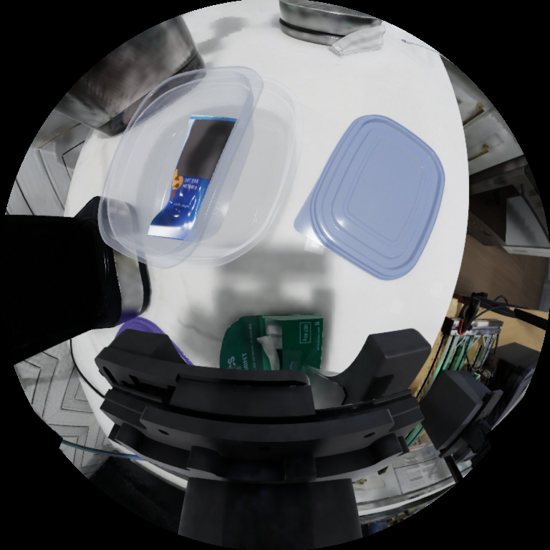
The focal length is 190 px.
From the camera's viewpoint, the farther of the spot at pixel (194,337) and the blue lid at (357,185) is the spot at pixel (194,337).
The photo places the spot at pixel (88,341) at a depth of 22.0 centimetres.
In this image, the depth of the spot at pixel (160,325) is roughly 18.5 centimetres.
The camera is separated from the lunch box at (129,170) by 11.3 centimetres.
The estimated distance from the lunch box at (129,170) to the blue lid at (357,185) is 19.9 centimetres.
